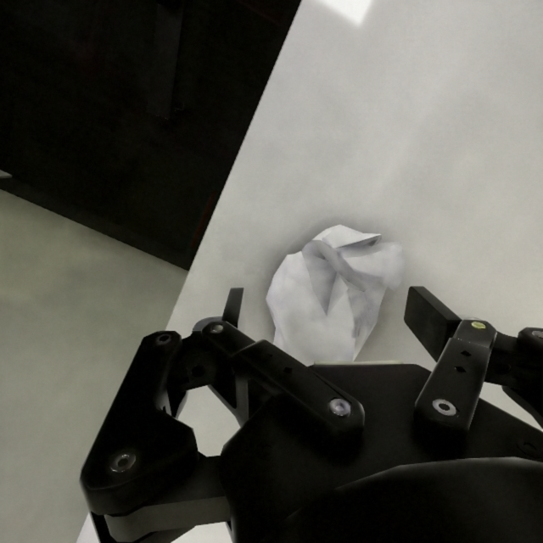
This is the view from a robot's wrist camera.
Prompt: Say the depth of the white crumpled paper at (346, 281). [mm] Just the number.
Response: 165

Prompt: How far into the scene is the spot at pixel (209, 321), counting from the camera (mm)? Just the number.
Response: 130

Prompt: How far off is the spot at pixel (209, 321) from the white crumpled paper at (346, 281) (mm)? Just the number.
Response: 78

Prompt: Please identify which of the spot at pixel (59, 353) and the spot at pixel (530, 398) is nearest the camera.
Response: spot at pixel (530, 398)

